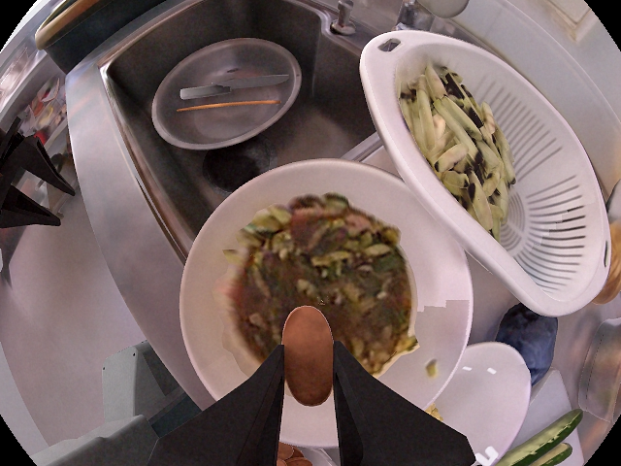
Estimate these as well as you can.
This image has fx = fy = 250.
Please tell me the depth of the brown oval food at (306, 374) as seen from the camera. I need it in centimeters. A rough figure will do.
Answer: 10
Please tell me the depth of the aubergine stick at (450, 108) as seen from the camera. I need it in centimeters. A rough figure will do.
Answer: 15
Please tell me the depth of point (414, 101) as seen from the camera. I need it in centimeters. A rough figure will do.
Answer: 17
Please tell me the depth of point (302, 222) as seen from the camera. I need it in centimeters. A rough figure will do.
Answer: 19
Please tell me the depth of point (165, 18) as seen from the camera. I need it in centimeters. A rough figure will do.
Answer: 34
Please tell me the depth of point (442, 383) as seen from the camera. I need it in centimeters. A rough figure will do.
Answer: 12
